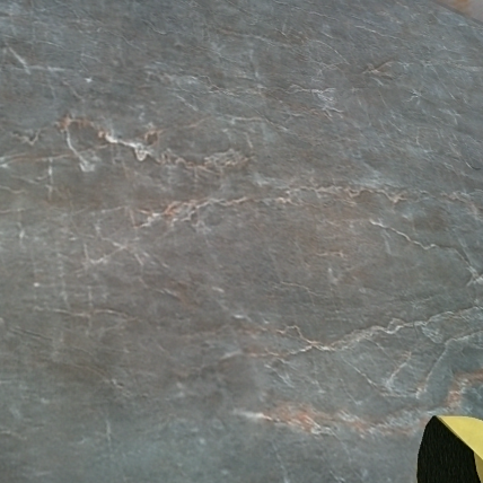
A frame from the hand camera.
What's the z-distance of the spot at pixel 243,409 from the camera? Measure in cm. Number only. 22.1
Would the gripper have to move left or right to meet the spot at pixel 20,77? left
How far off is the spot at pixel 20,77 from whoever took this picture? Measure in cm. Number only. 26.1
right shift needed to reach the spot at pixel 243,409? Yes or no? yes
